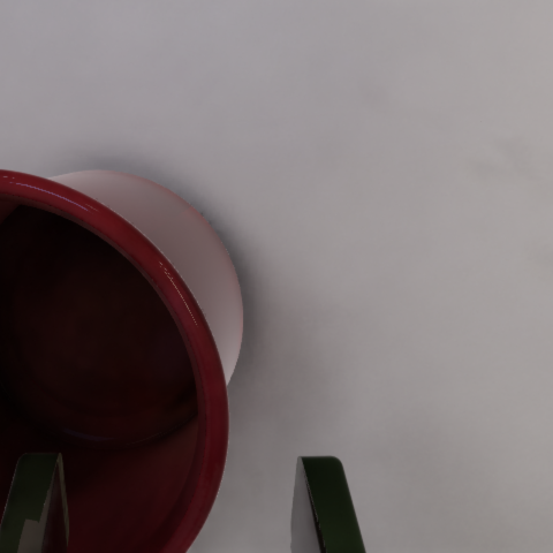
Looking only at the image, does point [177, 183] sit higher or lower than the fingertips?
In the image, point [177, 183] appears higher than the fingertips.
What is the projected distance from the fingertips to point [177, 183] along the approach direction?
11.2 cm in the pointing direction.
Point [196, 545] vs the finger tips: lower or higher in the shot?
Point [196, 545] is lower in the shot.
